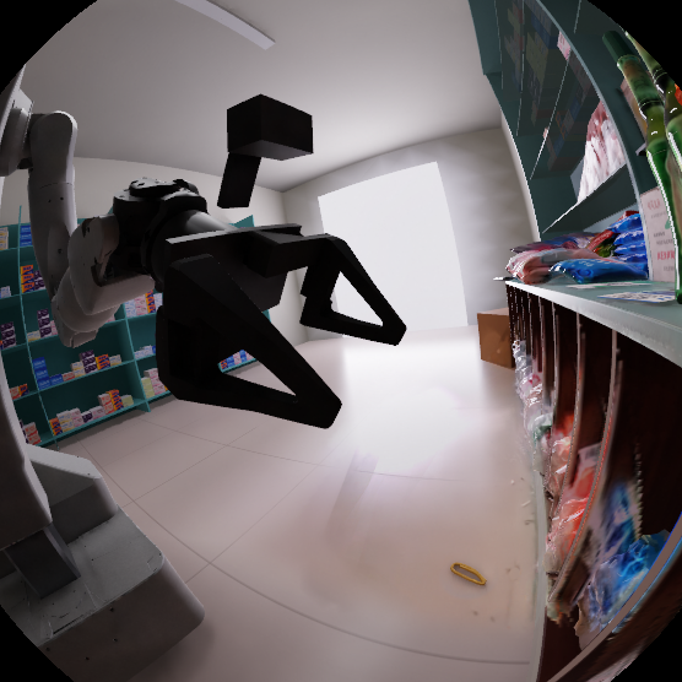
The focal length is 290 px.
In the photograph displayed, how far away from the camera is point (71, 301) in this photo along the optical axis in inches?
10.09

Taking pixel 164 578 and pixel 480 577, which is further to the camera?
pixel 480 577

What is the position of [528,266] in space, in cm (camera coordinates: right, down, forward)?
(46.3, -18.7, 61.3)

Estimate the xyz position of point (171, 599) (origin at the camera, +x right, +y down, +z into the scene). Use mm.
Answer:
(-322, 482, 332)

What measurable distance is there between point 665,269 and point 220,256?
2.205ft

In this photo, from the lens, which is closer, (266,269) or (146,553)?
(266,269)

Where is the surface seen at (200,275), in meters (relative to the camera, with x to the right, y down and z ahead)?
(-0.049, -0.023, 0.094)

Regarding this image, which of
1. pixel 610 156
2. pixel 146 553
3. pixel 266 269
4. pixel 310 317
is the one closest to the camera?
pixel 266 269

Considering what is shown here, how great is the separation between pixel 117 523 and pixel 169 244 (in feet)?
2.434

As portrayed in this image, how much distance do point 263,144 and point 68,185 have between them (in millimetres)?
630

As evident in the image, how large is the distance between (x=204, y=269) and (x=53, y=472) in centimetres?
74.4

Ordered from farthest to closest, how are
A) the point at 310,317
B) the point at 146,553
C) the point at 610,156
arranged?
1. the point at 610,156
2. the point at 146,553
3. the point at 310,317

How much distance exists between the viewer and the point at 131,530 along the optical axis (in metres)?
0.440

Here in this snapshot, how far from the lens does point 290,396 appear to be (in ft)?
0.366

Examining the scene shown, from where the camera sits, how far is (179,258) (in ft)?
0.384

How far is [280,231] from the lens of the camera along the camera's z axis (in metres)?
0.171

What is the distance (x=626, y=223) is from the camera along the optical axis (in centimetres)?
45.2

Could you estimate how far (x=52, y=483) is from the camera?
0.373 m

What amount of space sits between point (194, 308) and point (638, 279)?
27.18 inches

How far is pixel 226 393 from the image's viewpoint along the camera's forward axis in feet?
0.373

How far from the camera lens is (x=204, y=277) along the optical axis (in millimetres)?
94

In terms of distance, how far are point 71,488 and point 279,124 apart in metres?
0.790

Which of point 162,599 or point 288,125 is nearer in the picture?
point 288,125
